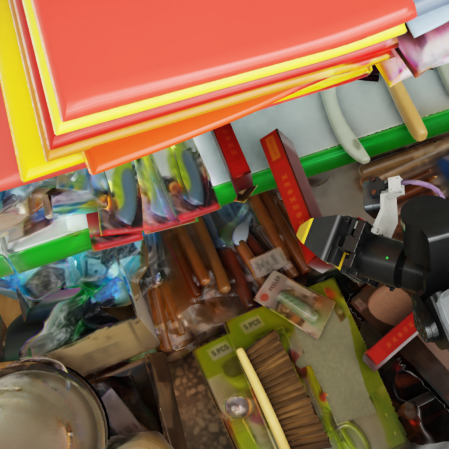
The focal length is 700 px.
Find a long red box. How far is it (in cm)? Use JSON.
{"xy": [292, 184], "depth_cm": 95.1}
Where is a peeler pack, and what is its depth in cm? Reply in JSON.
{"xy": [289, 292], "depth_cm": 126.6}
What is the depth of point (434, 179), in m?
1.366
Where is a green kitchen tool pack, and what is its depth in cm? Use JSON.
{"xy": [231, 395], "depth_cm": 121.8}
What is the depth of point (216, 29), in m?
0.708
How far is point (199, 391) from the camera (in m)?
1.443
